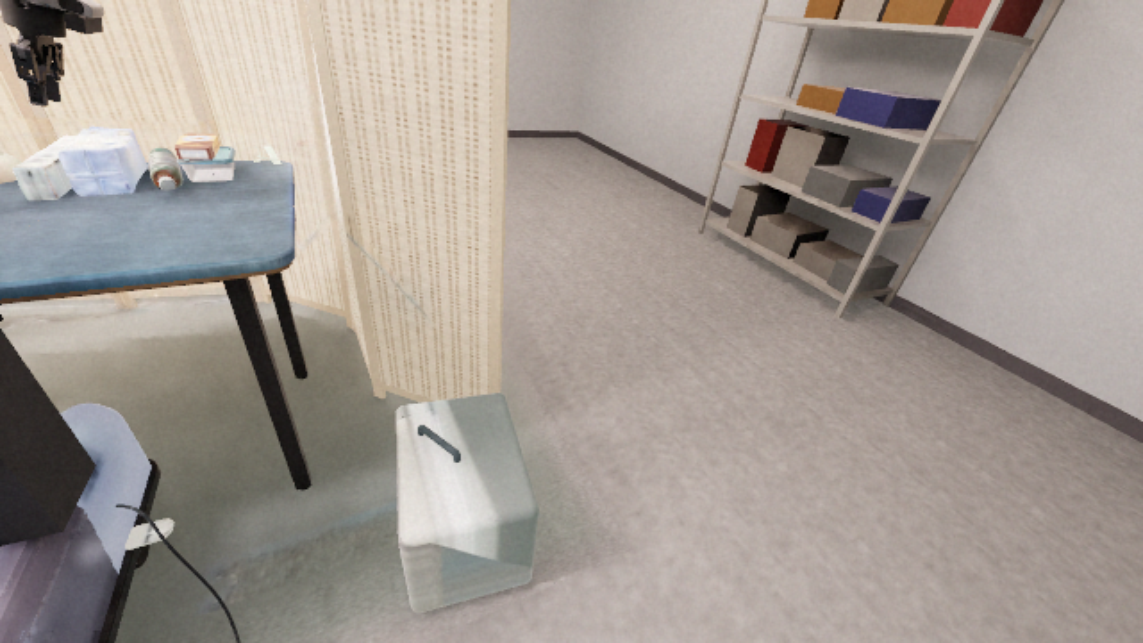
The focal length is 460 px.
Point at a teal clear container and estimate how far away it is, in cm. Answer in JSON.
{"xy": [211, 174], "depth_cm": 118.7}
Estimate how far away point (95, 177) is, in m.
1.037
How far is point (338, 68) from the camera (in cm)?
108.8
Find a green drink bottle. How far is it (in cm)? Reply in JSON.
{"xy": [163, 159], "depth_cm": 114.0}
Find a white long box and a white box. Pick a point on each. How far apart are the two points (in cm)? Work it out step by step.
White long box: pixel (45, 179), depth ≈ 98.4 cm
White box: pixel (481, 470), depth ≈ 108.2 cm
Difference in the image plane ≈ 112.8 cm
Depth difference = 108.2 − 98.4 = 9.8 cm
Total distance = √(difference in the image plane² + depth difference²) = √(112.8² + 9.8²) = 113.2 cm
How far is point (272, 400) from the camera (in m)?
1.139
